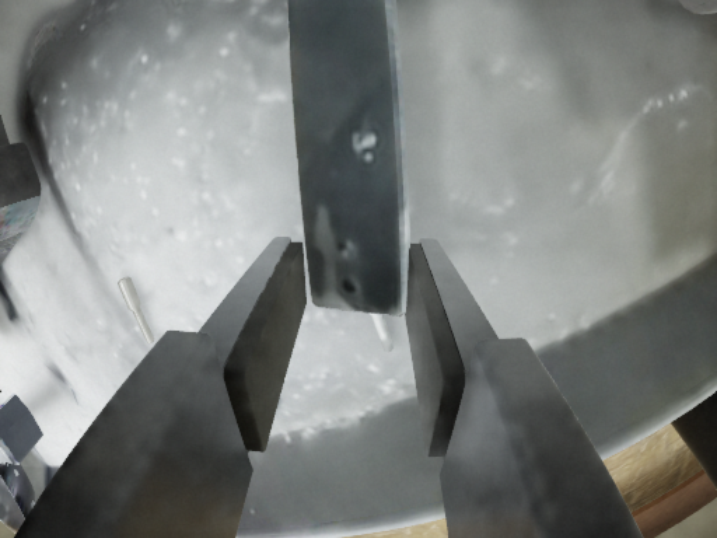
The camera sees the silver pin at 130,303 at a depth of 121 millimeters.
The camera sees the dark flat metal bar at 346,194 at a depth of 79 millimeters.
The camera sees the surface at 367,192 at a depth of 76 millimeters.
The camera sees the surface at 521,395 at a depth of 31 millimeters.
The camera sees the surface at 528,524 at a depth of 20 millimeters.
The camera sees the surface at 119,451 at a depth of 23 millimeters.
